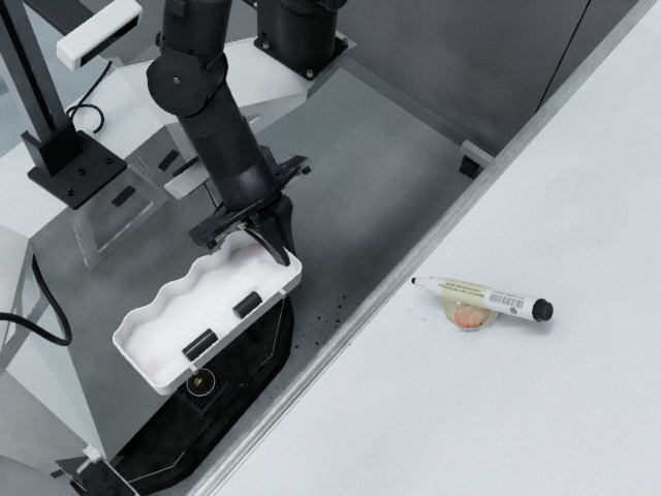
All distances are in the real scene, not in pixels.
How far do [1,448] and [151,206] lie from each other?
634 millimetres

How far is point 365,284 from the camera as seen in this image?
154.5cm

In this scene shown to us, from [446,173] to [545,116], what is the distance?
0.943 metres

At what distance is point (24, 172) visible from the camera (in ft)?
2.821

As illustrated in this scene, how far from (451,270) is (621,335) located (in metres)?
0.179

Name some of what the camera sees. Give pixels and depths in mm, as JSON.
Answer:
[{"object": "white tray", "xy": [221, 289], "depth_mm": 782}, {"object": "white uncapped marker", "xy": [466, 297], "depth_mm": 542}]

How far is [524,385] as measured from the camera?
484mm

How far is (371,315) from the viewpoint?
631mm

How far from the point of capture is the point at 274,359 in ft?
4.683

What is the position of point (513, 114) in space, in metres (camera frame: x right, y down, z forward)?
(0.390, -0.285, 1.546)

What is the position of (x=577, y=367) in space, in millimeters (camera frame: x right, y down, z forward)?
(161, 78, 474)

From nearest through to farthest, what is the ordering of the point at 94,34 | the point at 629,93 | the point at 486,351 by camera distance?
the point at 486,351 → the point at 94,34 → the point at 629,93

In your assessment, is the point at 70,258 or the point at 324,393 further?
the point at 70,258

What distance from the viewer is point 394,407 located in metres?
0.529

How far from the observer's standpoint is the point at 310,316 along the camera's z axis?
4.925ft

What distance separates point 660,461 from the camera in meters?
0.393

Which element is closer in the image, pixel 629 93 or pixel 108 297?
pixel 629 93

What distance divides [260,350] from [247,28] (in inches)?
35.49
